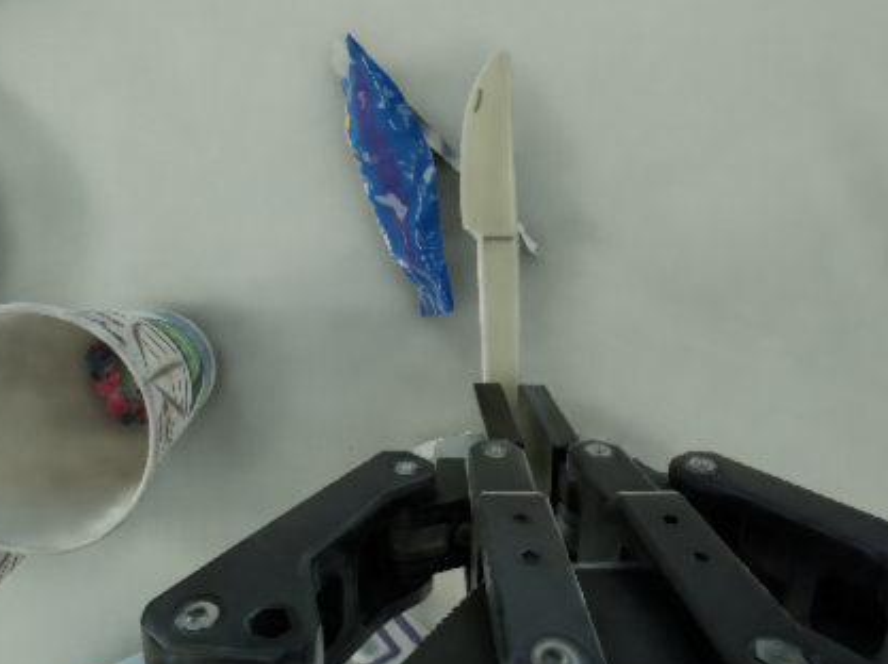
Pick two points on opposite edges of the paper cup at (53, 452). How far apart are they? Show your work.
Actual span ≈ 8.7 cm
Edge pixels: (47, 555), (62, 308)
Span in pixels = sqrt((62 - 47)^2 + (555 - 308)^2) = 247 px
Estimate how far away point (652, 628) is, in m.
0.09
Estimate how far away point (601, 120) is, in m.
0.32
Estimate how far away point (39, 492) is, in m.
0.26
